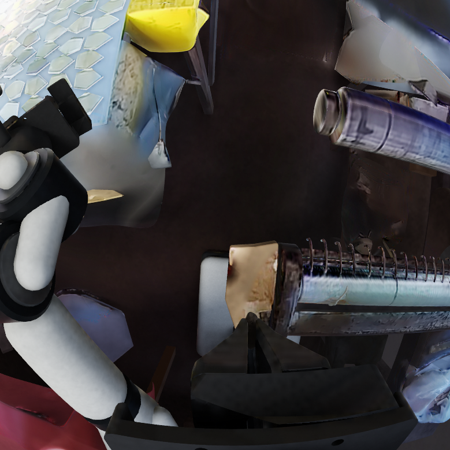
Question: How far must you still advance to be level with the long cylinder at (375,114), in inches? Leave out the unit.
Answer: 0.5

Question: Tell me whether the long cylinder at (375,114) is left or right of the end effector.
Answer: right

